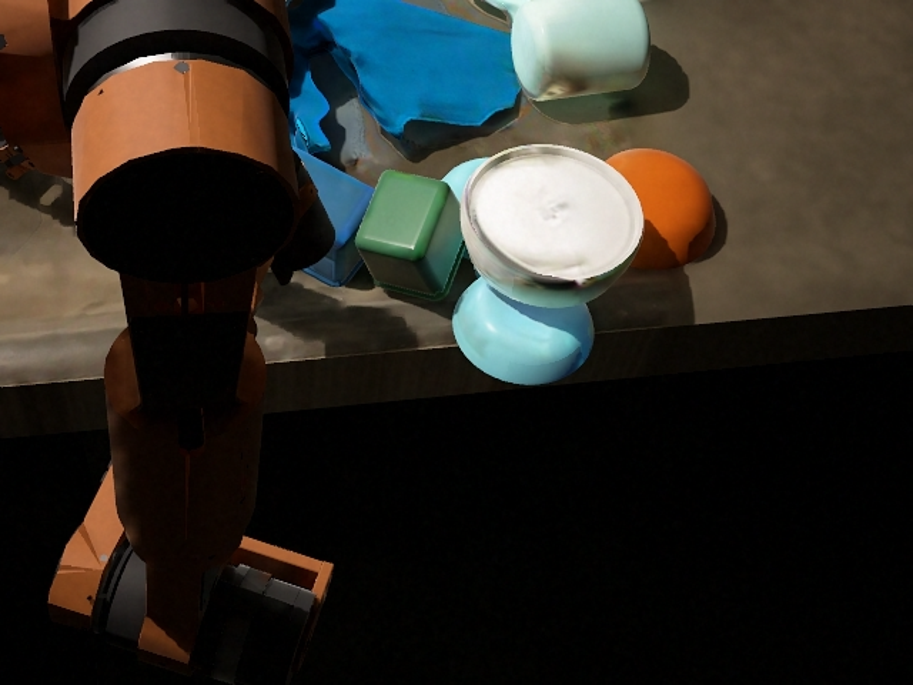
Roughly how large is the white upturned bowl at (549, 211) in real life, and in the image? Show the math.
Actual size ≈ 14.0 cm
Edges: (461, 226), (644, 226)
Size in pixels = 644 − 461 = 183 px
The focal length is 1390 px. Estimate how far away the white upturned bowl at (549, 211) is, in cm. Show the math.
Distance = focal length × actual size / size in pixels = 1390 × 14.0 / 183 = 106.3 cm
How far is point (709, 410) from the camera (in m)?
2.18
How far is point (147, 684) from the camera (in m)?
1.86
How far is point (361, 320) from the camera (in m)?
1.08
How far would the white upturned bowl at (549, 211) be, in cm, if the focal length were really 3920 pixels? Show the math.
Distance = focal length × actual size / size in pixels = 3920 × 14.0 / 183 = 299.9 cm
